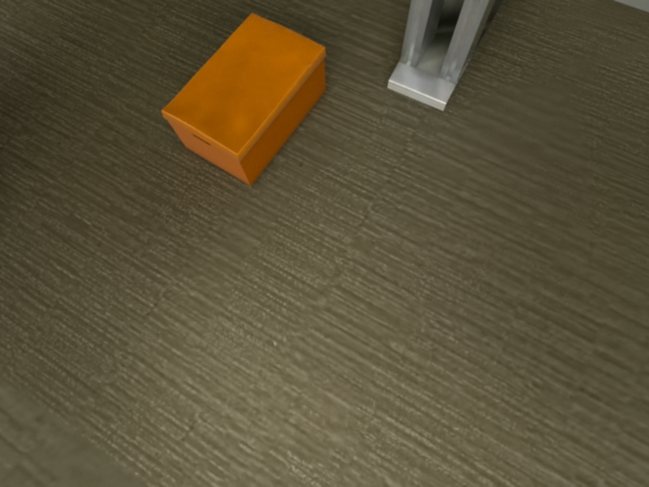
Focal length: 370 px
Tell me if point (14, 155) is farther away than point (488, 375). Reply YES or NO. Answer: YES.
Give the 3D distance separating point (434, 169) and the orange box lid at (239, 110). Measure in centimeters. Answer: Somewhere around 56.1cm.
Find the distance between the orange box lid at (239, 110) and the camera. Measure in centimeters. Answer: The orange box lid at (239, 110) sits about 95.1cm away.
